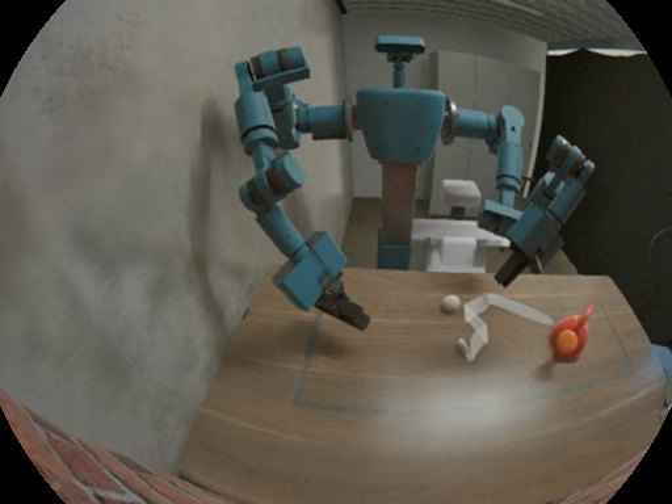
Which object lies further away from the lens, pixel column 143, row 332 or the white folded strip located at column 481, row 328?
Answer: white folded strip located at column 481, row 328
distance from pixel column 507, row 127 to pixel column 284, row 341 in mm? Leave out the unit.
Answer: 931
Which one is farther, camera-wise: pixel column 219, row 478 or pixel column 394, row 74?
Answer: pixel column 394, row 74
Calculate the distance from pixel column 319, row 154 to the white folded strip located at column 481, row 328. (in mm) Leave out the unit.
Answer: 1336
